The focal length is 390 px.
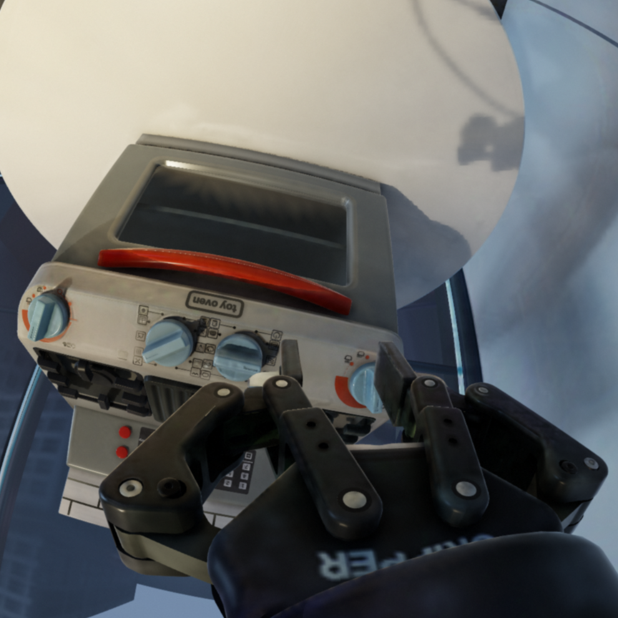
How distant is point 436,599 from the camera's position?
32 millimetres

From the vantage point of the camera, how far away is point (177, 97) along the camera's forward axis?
1.506ft

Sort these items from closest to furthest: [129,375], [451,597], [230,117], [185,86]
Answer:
[451,597], [129,375], [185,86], [230,117]

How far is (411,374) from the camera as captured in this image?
0.14m

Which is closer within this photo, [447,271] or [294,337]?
[294,337]

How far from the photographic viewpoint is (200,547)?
6.7 cm

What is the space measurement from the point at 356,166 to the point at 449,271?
288mm

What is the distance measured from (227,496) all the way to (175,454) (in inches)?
16.95

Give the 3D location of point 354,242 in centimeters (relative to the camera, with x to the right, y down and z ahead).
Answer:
(5.3, -7.8, 44.7)

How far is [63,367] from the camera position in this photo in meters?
0.38

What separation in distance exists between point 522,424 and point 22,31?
0.67 m

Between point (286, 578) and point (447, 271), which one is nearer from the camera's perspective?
point (286, 578)

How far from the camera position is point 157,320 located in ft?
1.00

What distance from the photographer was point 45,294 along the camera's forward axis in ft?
0.92

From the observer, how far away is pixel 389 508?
75 mm

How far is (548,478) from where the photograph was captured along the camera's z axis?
0.271 feet

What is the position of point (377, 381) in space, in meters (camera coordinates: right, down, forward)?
(0.031, 0.032, 0.167)

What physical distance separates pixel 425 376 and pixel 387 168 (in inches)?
18.90

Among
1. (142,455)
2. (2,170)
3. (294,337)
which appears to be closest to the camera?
(142,455)

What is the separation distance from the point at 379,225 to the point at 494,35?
29.8cm

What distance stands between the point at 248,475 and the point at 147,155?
444mm

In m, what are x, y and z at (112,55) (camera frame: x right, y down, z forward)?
(-0.252, -0.352, 0.397)

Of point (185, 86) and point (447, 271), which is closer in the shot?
point (185, 86)
